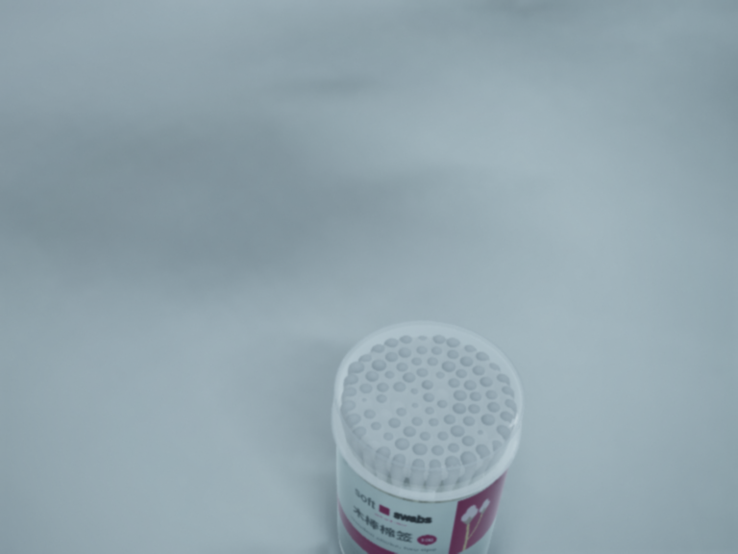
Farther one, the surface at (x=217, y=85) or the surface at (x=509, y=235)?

the surface at (x=217, y=85)

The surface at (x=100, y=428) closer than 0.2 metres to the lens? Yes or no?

no

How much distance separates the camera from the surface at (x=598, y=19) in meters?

~0.612 metres

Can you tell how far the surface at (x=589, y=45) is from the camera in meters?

~0.592 metres

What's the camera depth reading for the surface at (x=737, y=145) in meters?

~0.532 metres

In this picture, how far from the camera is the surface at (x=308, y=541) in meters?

~0.367 metres

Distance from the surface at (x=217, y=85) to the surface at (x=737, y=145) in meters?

~0.266 metres

